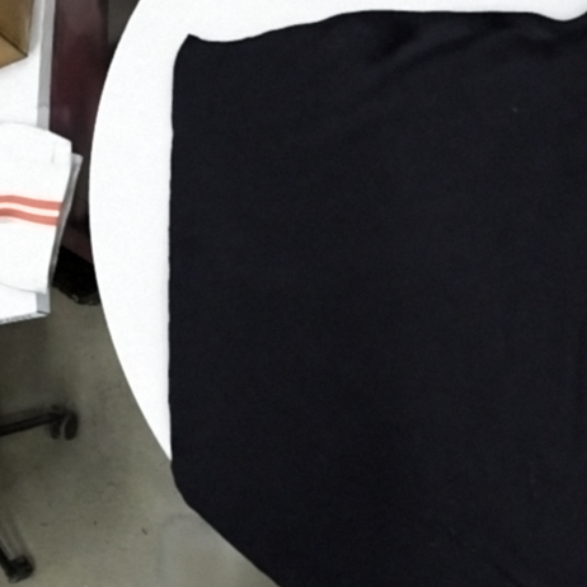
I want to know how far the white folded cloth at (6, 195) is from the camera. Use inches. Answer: Depth: 18.9 inches.
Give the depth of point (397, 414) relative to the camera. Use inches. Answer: I'd estimate 16.3 inches.
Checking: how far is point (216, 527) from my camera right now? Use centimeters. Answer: Roughly 42.6 centimeters from the viewpoint.
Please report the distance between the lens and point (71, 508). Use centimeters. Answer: 121.2 centimeters from the camera.
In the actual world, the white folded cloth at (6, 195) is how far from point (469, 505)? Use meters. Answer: Looks like 0.486 meters.
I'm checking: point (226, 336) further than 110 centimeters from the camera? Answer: No
